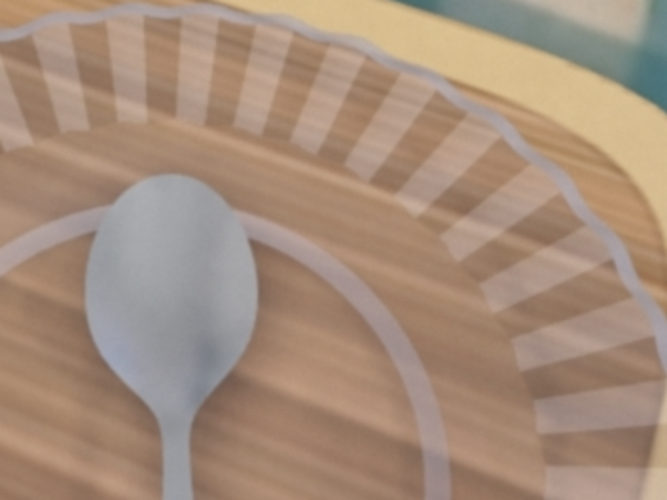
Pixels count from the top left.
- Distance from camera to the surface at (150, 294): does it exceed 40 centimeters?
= No
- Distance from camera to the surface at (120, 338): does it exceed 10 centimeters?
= Yes
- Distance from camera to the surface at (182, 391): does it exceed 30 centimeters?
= No
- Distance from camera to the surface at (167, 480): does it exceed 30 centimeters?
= No
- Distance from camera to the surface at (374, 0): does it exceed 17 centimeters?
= Yes
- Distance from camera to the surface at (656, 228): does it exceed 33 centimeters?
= No
